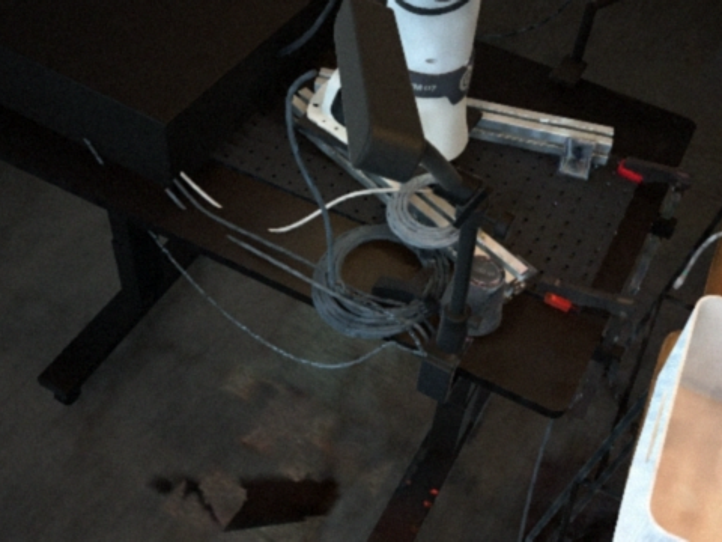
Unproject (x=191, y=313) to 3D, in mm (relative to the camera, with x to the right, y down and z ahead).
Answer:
(-369, 94, 2012)

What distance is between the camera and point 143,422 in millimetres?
1835

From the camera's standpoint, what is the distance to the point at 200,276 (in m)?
2.081

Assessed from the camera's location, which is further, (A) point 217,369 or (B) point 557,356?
(A) point 217,369

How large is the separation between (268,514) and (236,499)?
6.8 cm

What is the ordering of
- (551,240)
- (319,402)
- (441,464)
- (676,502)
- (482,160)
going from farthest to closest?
1. (319,402)
2. (441,464)
3. (482,160)
4. (551,240)
5. (676,502)

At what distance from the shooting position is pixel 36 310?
1993mm

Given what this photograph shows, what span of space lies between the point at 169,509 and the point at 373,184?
32.99 inches

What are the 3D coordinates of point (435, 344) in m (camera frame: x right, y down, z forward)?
(0.088, 0.086, 1.079)

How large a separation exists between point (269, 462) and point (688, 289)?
1.064 m

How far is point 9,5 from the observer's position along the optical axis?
1.273 metres

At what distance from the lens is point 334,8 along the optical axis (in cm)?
140.3

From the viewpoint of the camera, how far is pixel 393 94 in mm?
502

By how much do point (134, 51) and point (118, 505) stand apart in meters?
0.892

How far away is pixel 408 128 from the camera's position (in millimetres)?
479

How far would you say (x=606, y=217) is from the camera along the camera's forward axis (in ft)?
4.053

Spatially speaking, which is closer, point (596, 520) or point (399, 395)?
point (596, 520)
